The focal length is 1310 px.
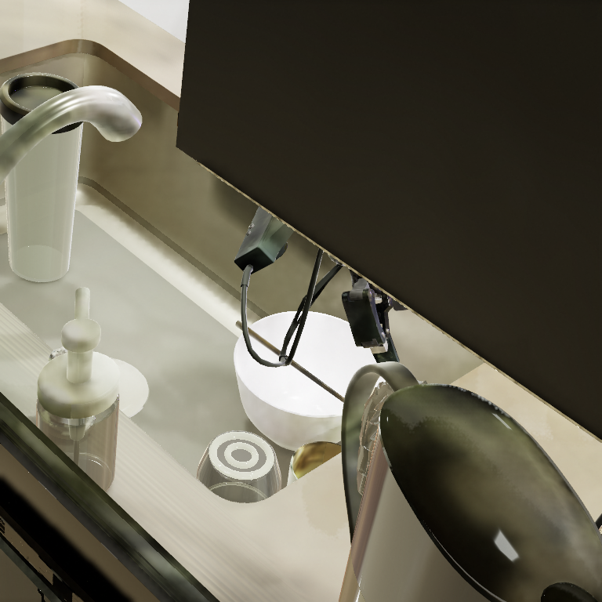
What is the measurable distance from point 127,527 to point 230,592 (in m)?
0.136

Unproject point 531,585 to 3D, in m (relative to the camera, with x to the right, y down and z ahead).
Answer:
(0.126, 0.155, 0.718)

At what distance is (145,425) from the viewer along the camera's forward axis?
4.719ft

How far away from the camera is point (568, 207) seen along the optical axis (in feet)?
1.669

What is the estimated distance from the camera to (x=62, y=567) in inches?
39.12

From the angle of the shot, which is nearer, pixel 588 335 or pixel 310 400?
pixel 588 335

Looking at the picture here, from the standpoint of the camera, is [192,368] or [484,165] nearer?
[484,165]

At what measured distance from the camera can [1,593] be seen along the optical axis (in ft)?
3.559

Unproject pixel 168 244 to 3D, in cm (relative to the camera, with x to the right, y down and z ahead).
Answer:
(-16.9, -7.2, 167.8)

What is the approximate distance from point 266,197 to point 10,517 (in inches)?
19.45

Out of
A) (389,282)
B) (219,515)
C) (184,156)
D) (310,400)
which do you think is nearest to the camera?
(389,282)

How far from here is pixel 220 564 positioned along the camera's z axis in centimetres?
101.9

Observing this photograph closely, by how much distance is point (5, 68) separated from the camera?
1.589 meters

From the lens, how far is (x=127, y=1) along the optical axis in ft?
9.976

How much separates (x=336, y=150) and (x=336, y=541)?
0.533 m

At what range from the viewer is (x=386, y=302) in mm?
1257

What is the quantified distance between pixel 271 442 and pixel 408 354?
17.9cm

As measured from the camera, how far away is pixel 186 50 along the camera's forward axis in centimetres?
64.0

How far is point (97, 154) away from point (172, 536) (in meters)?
0.815

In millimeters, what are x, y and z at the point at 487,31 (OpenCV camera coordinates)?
(72, -104, 506)

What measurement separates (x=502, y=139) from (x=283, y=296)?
104.8 centimetres

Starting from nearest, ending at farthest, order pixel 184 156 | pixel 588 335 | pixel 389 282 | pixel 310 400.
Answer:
pixel 588 335
pixel 389 282
pixel 310 400
pixel 184 156

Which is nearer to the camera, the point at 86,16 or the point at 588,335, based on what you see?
the point at 588,335
